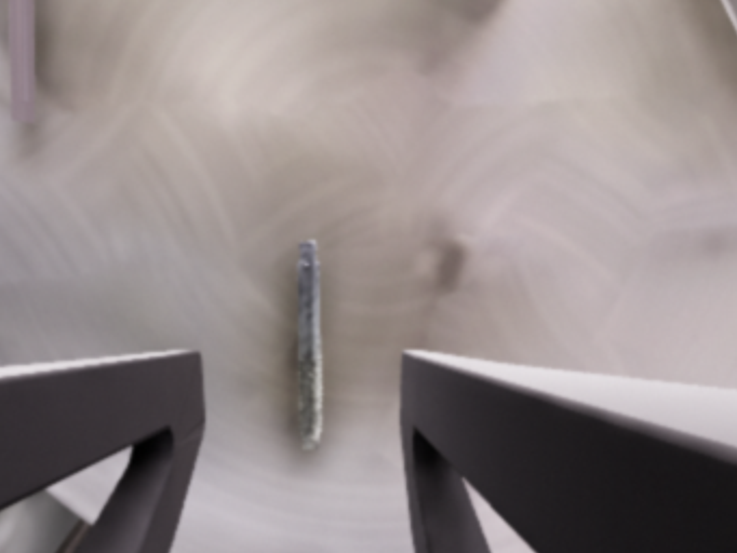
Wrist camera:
distance from the small tap @ <312, 348> to pixel <275, 400>? (Unit: mm) Tell me briefly. They're about 20 millimetres apart.
Depth reading at the small tap @ <312, 348>? (Unit: mm) Tell me briefly. About 115 millimetres.
Work out how far pixel <85, 493> is from the camera's viewpoint. (Unit: mm) Tell me briefly. I'd say 129 millimetres.
